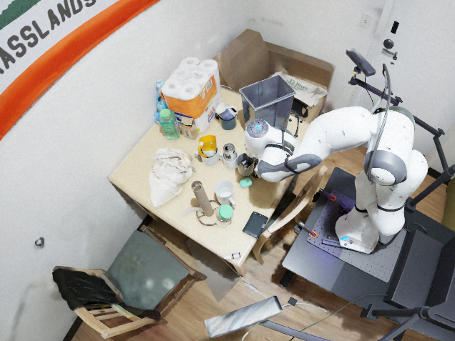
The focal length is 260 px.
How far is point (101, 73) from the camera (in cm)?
100.5
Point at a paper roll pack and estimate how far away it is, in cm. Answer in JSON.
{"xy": [199, 76], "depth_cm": 129.7}
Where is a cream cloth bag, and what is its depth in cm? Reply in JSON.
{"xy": [167, 169], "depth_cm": 120.3}
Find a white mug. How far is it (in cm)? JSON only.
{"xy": [228, 193], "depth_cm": 127.1}
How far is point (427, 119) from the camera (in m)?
1.973
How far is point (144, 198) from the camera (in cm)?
125.9
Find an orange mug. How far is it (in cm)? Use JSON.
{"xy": [211, 141], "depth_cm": 124.0}
